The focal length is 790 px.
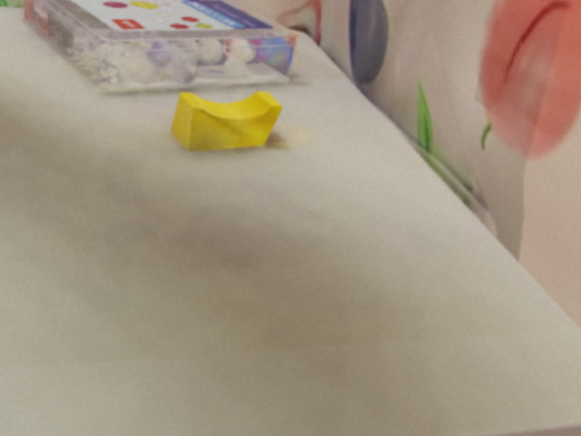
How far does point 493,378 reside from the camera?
1.025ft

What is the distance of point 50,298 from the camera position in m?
0.326

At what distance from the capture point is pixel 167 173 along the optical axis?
0.448 m

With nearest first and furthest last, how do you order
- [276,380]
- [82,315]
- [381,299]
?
[276,380]
[82,315]
[381,299]

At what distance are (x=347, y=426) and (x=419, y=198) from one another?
20.7 cm

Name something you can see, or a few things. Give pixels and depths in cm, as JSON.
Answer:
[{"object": "plastic box", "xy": [156, 27], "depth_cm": 57.8}, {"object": "yellow block", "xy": [246, 125], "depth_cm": 48.8}]

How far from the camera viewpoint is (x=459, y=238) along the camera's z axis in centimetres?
41.8

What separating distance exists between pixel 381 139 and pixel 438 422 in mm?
284

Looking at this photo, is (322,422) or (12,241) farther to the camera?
(12,241)

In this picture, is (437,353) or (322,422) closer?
(322,422)

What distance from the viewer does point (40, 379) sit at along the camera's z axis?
0.926 feet

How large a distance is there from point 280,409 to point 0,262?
0.145m

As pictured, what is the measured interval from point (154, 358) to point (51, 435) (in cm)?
5.1

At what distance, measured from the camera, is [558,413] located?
11.70 inches

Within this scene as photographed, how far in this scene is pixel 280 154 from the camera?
19.43 inches

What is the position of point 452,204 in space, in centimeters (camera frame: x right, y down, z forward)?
(9.5, -0.8, 45.6)

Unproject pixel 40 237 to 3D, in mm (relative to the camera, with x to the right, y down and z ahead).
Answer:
(-114, 9, 369)

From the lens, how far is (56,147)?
0.461m
